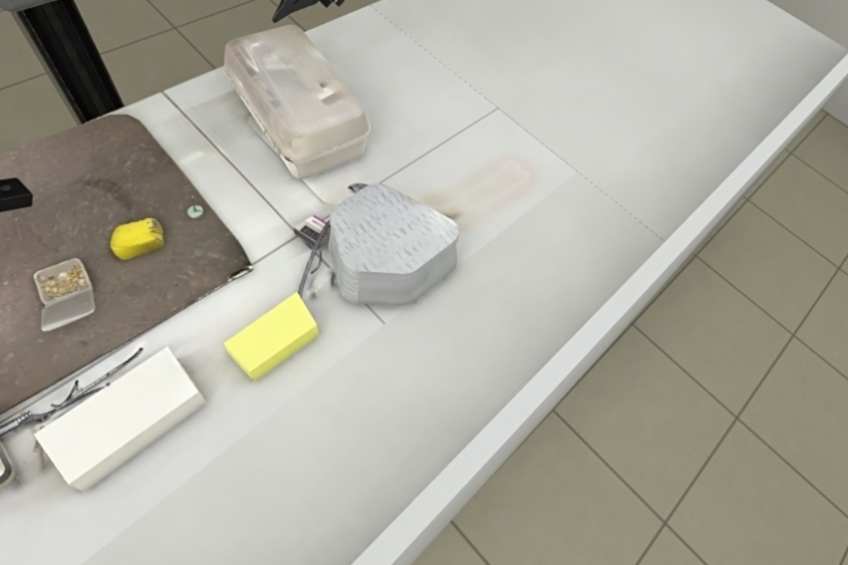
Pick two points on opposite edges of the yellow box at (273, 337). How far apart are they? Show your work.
Real span ≈ 7.0 cm
Endpoints: (259, 317), (287, 357)
Span in pixels = √((287 − 259)² + (357 − 317)²) = 49 px
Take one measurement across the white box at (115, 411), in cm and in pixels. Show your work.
Real span ≈ 9.2 cm
Endpoints: (100, 389), (141, 450)
Span in pixels = √((141 − 100)² + (450 − 389)²) = 73 px
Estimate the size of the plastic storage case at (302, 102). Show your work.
Real span ≈ 28.3 cm
Endpoints: (256, 32), (342, 164)
Span in pixels = √((342 − 256)² + (164 − 32)²) = 158 px
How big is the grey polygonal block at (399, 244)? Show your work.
Real span ≈ 19.9 cm
Endpoints: (329, 241), (456, 247)
Span in pixels = √((456 − 329)² + (247 − 241)²) = 127 px
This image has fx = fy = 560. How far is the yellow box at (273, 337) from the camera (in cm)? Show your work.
Depth = focal length × real span ÷ span in pixels = 560 × 7.0 ÷ 49 = 80.0 cm
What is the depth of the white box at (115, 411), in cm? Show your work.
Depth = focal length × real span ÷ span in pixels = 560 × 9.2 ÷ 73 = 70.6 cm
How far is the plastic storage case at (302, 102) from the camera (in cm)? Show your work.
Depth = focal length × real span ÷ span in pixels = 560 × 28.3 ÷ 158 = 100.3 cm
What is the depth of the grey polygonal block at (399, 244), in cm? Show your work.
Depth = focal length × real span ÷ span in pixels = 560 × 19.9 ÷ 127 = 87.7 cm
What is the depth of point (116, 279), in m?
0.843
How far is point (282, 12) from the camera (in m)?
0.870
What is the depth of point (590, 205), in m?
1.086
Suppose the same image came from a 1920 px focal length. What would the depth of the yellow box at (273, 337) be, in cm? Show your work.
Depth = focal length × real span ÷ span in pixels = 1920 × 7.0 ÷ 49 = 274.3 cm
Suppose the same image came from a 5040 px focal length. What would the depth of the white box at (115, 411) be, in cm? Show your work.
Depth = focal length × real span ÷ span in pixels = 5040 × 9.2 ÷ 73 = 635.2 cm
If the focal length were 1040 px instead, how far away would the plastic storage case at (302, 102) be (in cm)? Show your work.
Depth = focal length × real span ÷ span in pixels = 1040 × 28.3 ÷ 158 = 186.3 cm
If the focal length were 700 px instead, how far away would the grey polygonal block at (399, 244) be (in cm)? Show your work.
Depth = focal length × real span ÷ span in pixels = 700 × 19.9 ÷ 127 = 109.7 cm
